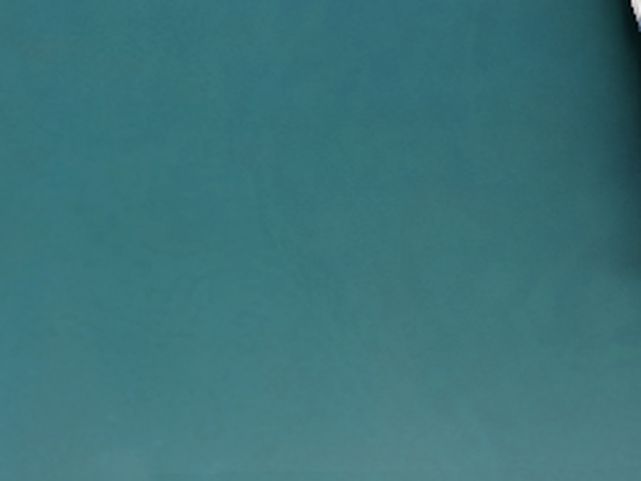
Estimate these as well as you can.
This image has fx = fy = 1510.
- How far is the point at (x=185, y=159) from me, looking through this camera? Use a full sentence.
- Looking through the camera, the point at (x=185, y=159) is about 0.292 meters away.
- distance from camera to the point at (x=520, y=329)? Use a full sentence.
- The point at (x=520, y=329) is at a depth of 0.296 meters.
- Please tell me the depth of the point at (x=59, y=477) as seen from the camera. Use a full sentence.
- The point at (x=59, y=477) appears at a camera distance of 0.283 meters.
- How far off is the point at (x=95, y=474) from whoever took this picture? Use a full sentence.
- The point at (x=95, y=474) has a depth from the camera of 0.284 meters.
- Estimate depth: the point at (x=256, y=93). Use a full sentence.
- The estimated depth of the point at (x=256, y=93) from the camera is 0.295 meters.
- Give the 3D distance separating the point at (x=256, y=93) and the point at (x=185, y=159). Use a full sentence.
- The distance of the point at (x=256, y=93) from the point at (x=185, y=159) is about 0.019 meters.
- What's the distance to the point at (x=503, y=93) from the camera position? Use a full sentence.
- The range from the camera to the point at (x=503, y=93) is 0.300 meters.
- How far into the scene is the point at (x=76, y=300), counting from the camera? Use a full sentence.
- From where the picture was taken, the point at (x=76, y=300) is about 0.286 meters away.
